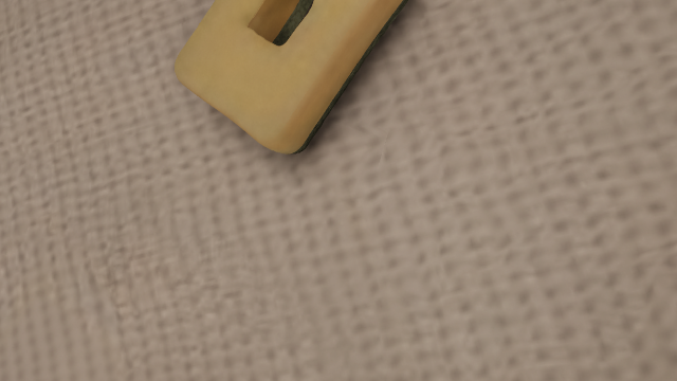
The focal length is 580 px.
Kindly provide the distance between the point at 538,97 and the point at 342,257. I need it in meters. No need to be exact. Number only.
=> 0.11
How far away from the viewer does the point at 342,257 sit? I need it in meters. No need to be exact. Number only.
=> 0.26
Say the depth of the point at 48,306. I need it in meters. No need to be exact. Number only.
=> 0.31
